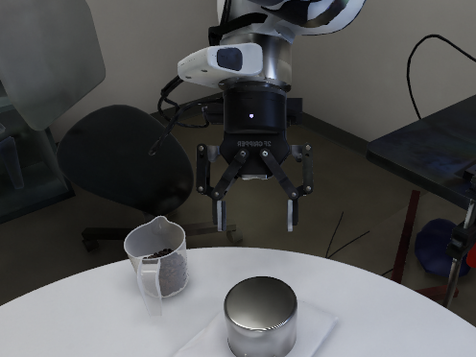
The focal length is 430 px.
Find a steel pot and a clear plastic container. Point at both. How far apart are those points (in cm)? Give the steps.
Steel pot: pixel (256, 332), depth ≈ 48.9 cm
Clear plastic container: pixel (158, 230), depth ≈ 63.3 cm
Gap across the image ≈ 19.4 cm
Depth gap = 63.3 − 48.9 = 14.4 cm
Distance = √(gap across the image² + depth gap²) = √(19.4² + 14.4²) = 24.2 cm
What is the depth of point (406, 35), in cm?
190.1
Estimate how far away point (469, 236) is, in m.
0.564
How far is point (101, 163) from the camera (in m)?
1.403
